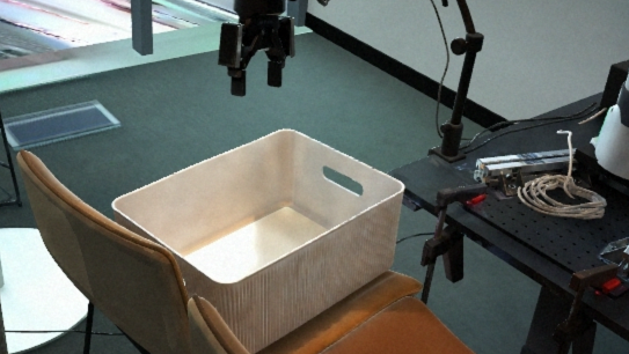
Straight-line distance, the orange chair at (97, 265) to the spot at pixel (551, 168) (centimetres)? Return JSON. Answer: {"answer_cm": 82}
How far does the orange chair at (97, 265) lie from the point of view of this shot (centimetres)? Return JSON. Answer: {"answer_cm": 104}
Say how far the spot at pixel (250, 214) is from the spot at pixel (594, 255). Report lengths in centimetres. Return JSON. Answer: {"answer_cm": 59}
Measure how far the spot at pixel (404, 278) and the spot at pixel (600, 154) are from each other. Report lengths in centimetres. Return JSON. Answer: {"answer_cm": 42}
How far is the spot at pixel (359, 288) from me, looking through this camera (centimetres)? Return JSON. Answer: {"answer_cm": 130}
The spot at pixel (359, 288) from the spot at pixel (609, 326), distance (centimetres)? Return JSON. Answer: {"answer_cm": 38}
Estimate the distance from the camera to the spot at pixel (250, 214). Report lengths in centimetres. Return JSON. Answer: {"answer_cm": 146}
